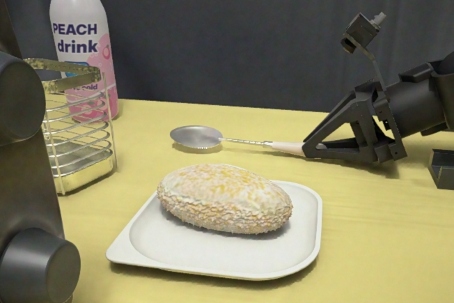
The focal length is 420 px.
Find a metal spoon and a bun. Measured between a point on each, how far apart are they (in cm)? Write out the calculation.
Metal spoon: pixel (185, 136), depth ≈ 49.9 cm
Bun: pixel (239, 212), depth ≈ 30.9 cm
Difference across the image ≈ 11.2 cm
Depth difference = 49.9 - 30.9 = 19.0 cm
Distance = √(difference across the image² + depth difference²) = √(11.2² + 19.0²) = 22.1 cm
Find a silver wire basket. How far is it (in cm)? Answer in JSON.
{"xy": [76, 173], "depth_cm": 38.7}
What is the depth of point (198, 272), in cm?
27.4
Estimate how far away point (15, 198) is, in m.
0.173
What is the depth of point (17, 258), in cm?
17.0
